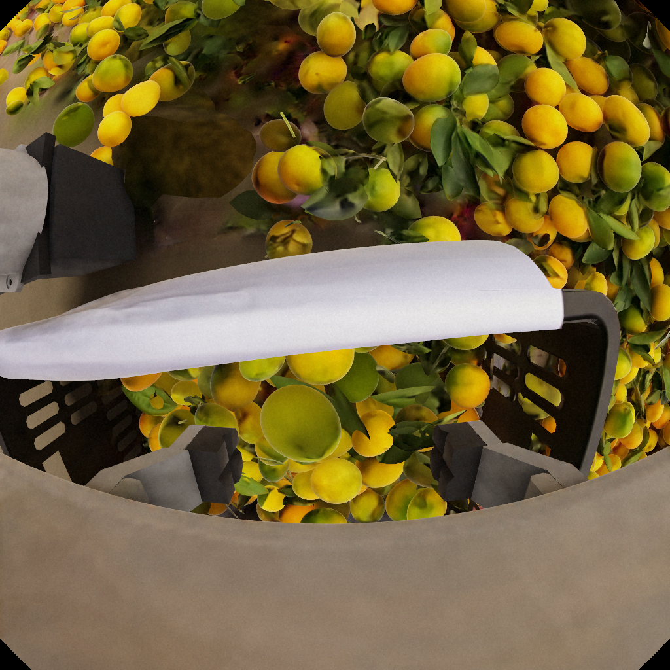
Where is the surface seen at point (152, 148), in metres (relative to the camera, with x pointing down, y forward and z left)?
(-0.263, 0.332, 0.258)

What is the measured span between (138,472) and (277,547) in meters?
0.05

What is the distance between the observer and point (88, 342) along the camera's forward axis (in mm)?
128

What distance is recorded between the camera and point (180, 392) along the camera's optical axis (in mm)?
327

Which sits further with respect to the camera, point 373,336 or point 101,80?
point 101,80

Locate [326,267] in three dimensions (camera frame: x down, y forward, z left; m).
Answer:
(-0.034, 0.154, 0.004)

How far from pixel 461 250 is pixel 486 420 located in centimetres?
23.0

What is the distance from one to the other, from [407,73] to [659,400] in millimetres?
703

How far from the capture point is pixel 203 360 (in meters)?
0.13

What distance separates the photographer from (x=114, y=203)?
13.12 inches

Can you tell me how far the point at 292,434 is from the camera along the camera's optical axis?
10.13 inches

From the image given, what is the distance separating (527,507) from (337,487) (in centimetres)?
29.7

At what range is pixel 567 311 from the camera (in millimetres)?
130

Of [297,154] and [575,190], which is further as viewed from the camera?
[575,190]

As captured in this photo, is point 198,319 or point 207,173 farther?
point 207,173

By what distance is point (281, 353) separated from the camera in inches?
5.15

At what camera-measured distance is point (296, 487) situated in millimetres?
339
